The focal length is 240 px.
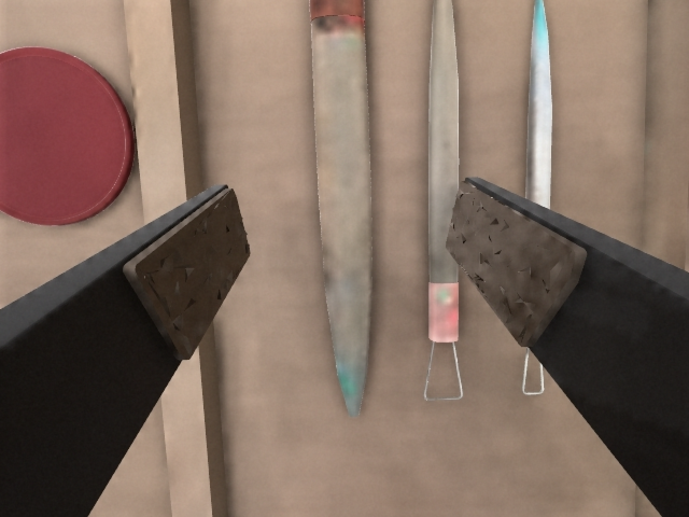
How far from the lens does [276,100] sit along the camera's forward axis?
0.422 feet

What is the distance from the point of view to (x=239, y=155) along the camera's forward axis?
130mm

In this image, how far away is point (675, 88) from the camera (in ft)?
0.396

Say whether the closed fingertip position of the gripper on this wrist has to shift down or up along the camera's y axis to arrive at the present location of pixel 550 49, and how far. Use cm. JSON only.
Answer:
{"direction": "up", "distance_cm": 9.8}

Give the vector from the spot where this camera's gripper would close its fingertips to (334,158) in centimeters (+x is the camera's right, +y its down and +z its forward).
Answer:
(-0.6, -3.7, 3.9)

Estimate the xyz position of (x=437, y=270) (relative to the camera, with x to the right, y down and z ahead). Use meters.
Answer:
(0.049, 0.007, 0.129)

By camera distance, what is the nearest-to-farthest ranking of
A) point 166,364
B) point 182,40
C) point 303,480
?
point 166,364 < point 182,40 < point 303,480

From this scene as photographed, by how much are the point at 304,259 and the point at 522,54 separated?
160 millimetres

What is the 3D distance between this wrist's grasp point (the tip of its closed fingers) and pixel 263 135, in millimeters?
83

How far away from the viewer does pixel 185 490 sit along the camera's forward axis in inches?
5.00

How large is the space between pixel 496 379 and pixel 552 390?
0.113 feet

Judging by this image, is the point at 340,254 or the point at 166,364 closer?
the point at 166,364

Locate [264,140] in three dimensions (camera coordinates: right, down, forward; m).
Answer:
(-0.043, -0.063, 0.130)

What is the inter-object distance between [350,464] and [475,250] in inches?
5.88

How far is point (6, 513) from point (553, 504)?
240 mm

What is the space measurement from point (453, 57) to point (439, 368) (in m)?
0.166

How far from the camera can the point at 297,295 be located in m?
0.137

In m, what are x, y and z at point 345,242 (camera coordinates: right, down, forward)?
(0.000, -0.008, 0.126)

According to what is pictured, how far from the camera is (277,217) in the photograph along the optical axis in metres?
0.133

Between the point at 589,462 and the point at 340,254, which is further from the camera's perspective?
the point at 589,462

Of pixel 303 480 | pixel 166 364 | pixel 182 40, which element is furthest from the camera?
pixel 303 480

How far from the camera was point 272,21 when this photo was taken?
12.6cm

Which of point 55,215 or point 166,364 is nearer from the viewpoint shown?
point 166,364

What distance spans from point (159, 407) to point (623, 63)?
1.049 feet

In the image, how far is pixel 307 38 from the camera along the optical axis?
127mm

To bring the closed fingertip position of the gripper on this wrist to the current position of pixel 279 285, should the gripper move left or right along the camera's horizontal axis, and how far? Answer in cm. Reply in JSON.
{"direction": "left", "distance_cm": 3.8}

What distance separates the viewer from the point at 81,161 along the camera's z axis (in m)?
0.126
